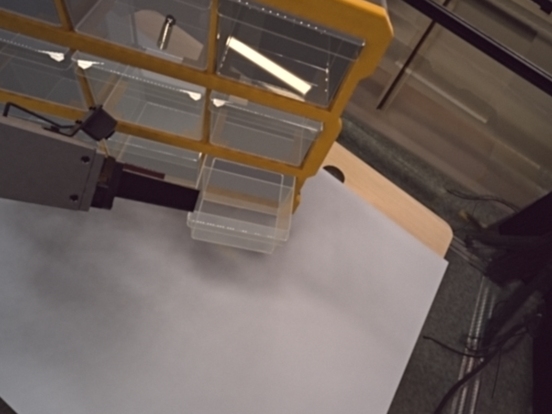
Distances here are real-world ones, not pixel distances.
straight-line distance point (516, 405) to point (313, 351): 109.0 cm
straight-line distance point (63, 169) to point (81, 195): 2.0 cm
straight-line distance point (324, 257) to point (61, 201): 34.6 cm
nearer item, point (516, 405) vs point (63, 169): Point (63, 169)
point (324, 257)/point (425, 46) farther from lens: Point (425, 46)
